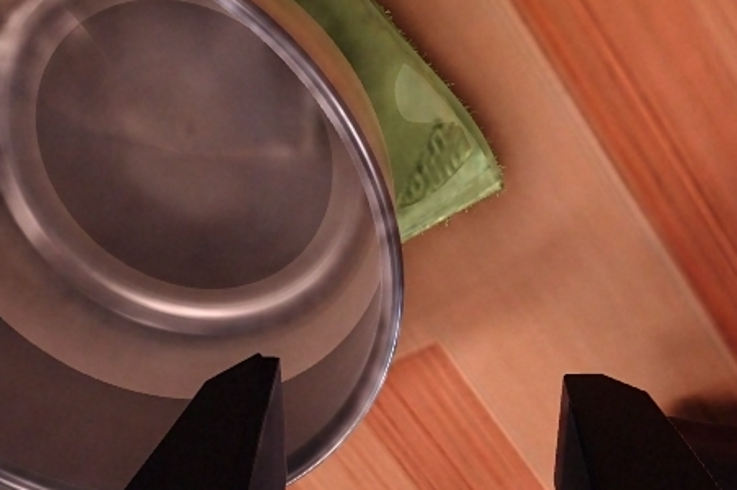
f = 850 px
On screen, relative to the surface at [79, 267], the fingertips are lower.
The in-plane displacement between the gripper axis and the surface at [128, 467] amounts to 6.1cm to the left and 4.2cm down.
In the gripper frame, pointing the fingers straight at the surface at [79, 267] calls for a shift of 8.3cm to the left and 1.9cm down.
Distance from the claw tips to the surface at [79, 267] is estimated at 11.5cm.
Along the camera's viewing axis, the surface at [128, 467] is 17.7cm out.
